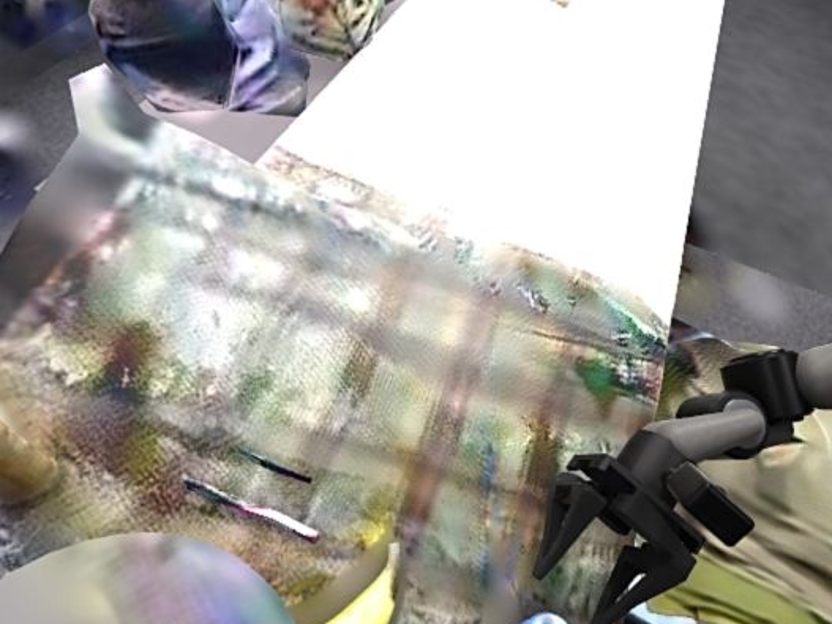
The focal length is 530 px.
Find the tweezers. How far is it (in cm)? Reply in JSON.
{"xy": [218, 495], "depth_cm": 45.9}
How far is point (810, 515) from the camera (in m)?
0.74
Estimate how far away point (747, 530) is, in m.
0.33
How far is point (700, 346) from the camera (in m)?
0.89
